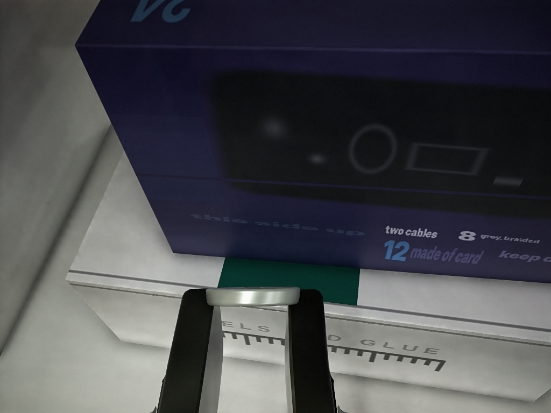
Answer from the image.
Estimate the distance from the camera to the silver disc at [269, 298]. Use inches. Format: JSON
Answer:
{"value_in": 3.6}
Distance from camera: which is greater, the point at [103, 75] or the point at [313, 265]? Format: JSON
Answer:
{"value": "point at [313, 265]"}
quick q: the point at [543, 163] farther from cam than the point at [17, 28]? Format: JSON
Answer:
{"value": false}
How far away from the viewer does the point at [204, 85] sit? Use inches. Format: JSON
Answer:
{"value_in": 5.3}
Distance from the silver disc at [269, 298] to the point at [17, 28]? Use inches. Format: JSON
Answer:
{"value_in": 9.7}
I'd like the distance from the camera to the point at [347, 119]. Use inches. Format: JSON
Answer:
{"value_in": 5.4}
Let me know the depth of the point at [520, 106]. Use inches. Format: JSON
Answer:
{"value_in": 5.0}
